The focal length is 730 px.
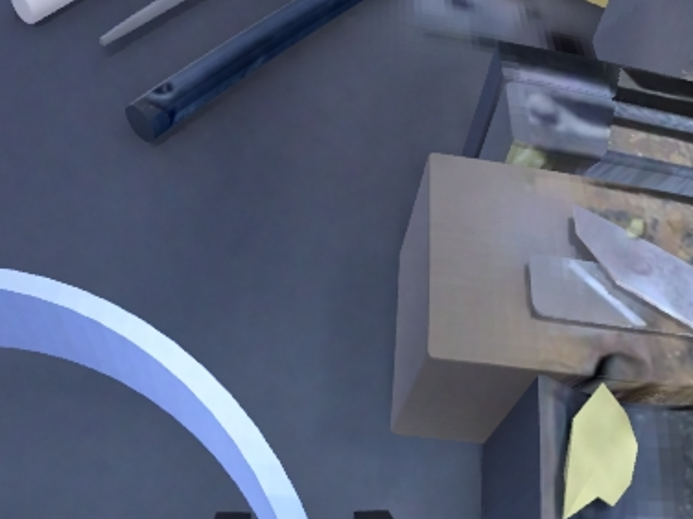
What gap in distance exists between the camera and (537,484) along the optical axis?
0.133 metres

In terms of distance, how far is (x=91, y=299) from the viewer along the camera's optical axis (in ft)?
0.283

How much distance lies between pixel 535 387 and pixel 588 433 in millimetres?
15

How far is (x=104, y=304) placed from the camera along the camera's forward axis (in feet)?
0.282

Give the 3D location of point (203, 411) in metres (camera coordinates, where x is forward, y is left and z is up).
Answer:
(0.083, 0.017, -0.018)

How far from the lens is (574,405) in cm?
14.6

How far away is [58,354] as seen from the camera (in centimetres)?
10.0

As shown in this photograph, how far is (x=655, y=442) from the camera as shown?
0.148 metres

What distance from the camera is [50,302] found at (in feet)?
0.281

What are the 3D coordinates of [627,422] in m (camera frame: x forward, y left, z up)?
(0.146, -0.061, -0.034)

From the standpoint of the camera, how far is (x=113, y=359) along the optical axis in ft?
0.306

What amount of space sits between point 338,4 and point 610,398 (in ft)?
0.583
